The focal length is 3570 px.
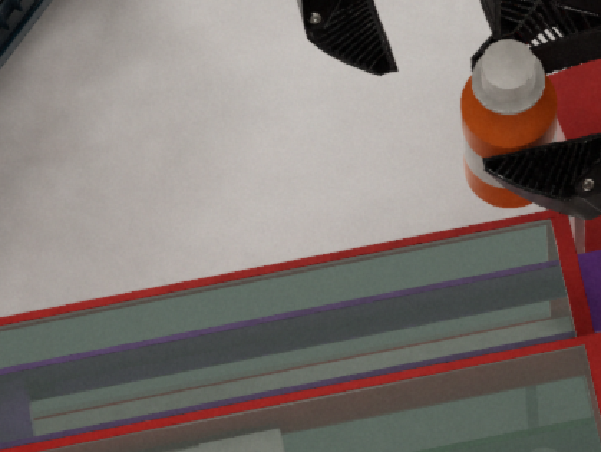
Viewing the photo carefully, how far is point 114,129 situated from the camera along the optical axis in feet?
5.948

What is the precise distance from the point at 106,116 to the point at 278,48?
0.310 feet

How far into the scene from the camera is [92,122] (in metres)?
1.816

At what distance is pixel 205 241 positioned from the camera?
1.786m

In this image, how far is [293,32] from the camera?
5.988 ft

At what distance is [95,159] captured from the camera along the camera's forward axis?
1.808 metres

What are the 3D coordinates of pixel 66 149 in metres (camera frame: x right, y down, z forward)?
(-0.119, -0.039, 1.811)

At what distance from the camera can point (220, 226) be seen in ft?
5.869

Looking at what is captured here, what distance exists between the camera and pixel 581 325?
1584 mm

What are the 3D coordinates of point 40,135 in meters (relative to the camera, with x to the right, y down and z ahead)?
(-0.132, -0.046, 1.815)

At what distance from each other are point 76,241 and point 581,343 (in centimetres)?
34.7

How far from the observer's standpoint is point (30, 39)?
1.836 m

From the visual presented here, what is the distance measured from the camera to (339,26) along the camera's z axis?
1390 millimetres

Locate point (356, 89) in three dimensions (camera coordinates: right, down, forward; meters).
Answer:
(0.028, -0.069, 1.810)
